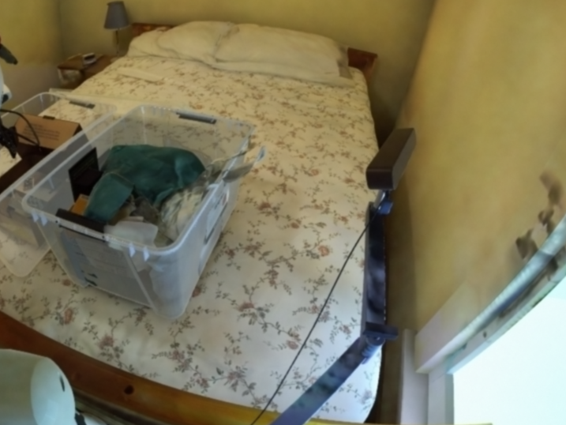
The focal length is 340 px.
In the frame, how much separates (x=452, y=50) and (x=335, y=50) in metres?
0.79

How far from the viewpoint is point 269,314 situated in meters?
0.76

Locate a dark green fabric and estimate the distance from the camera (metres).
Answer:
(133, 163), 0.759 metres

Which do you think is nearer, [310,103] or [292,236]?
[292,236]

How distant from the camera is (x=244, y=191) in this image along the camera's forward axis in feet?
3.60

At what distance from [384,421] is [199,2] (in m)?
2.65

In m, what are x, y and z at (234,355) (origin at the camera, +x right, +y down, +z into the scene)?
(-0.106, 0.302, 0.667)

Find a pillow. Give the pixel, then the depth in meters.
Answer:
(285, 62), 1.748 meters

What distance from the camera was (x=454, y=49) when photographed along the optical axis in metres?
1.27

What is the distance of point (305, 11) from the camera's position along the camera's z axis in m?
1.98

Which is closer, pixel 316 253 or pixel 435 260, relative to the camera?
pixel 316 253

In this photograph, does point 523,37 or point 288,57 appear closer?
point 523,37

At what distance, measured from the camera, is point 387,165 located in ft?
1.23

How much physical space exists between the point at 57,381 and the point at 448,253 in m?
1.05

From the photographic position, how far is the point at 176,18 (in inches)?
83.30

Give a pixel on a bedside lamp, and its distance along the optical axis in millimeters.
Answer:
(118, 21), 1941 millimeters

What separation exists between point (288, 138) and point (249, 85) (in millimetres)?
523

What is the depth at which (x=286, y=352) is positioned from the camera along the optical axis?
68.5 centimetres

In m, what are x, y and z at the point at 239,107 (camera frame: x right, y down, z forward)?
(-0.201, -0.474, 1.473)

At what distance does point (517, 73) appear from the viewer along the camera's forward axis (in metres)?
0.70
